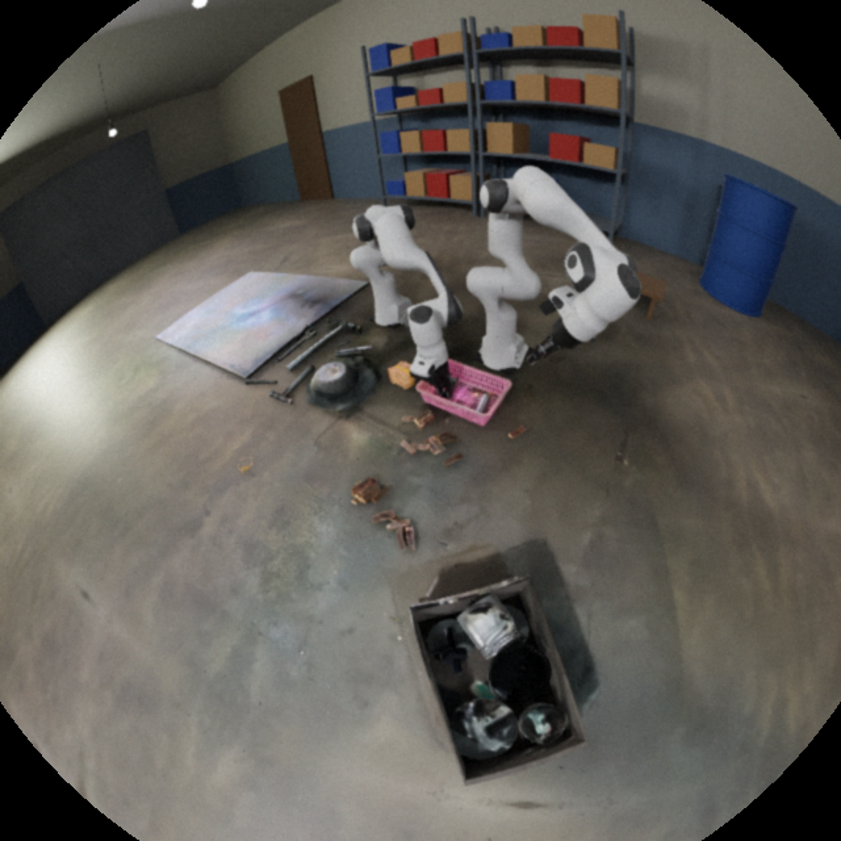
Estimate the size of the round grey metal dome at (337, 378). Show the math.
Actual span ≈ 19.6 cm
Opposite edges: (311, 391), (356, 369)
Apparent span = √((356 - 311)² + (391 - 369)²) = 50 px
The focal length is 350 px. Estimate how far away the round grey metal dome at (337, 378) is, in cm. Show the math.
Distance from the camera = focal length · actual span / apparent span = 350 · 19.6 / 50 = 137.2 cm
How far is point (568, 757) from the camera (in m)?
0.454
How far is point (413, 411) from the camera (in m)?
1.201
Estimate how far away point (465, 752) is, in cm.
46.0
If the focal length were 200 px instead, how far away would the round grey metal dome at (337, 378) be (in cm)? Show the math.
Distance from the camera = focal length · actual span / apparent span = 200 · 19.6 / 50 = 78.4 cm
